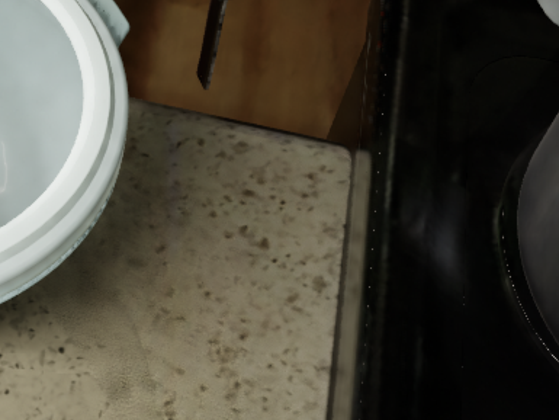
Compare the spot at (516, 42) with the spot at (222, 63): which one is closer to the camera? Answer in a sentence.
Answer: Pretty sure it's the spot at (516, 42).
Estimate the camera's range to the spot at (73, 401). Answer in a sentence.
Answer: I'd say 52.0 centimetres.
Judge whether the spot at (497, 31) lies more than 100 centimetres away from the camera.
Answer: no
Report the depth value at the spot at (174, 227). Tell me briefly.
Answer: Roughly 57.5 centimetres.
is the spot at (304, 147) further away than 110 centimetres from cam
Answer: no
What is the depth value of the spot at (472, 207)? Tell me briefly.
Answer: Estimated at 56.0 centimetres.
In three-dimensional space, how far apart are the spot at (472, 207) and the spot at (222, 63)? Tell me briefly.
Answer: Around 121.2 centimetres, point to point.
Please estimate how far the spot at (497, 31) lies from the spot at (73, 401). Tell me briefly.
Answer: Estimated: 27.3 centimetres.
